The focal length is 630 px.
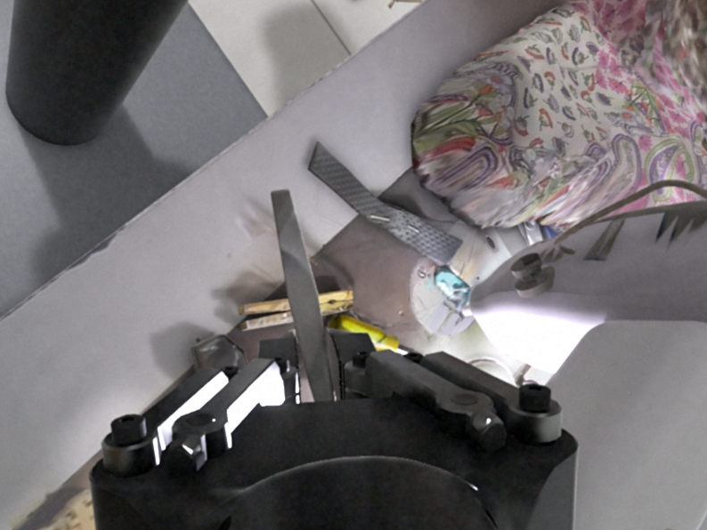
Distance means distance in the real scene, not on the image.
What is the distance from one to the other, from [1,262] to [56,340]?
50.8 cm

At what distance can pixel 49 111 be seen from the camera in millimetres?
683

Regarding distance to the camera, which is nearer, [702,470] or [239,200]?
[702,470]

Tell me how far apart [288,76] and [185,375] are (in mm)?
1006

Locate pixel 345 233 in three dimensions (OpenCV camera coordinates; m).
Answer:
(-0.005, -0.021, 0.423)

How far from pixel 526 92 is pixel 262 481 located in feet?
1.393

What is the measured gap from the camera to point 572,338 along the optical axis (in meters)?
0.327

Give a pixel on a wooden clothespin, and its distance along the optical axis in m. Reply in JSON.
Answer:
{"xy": [288, 317], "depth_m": 0.384}

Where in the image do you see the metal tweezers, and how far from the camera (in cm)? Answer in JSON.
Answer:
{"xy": [286, 220], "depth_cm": 21.7}

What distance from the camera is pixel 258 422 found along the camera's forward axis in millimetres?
134

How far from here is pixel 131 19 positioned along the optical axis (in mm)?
469

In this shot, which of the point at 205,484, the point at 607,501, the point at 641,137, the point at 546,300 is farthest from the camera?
the point at 641,137

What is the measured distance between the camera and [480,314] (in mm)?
396

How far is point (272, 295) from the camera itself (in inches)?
15.42

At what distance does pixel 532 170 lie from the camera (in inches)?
18.31

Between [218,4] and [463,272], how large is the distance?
3.103ft

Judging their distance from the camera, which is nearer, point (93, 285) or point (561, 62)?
point (93, 285)

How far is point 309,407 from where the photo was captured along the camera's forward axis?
141 mm

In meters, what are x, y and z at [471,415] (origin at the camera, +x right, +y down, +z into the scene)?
(0.022, 0.029, 0.121)

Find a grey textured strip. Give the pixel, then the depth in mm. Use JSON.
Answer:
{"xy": [410, 226], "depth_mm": 444}
